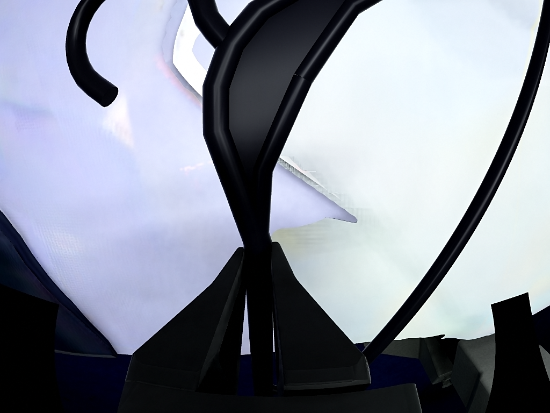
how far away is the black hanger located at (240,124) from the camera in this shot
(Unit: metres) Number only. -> 0.104
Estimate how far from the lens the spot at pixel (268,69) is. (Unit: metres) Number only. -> 0.097
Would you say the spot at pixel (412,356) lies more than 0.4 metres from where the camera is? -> Yep.
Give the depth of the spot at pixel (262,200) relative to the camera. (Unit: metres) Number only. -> 0.112
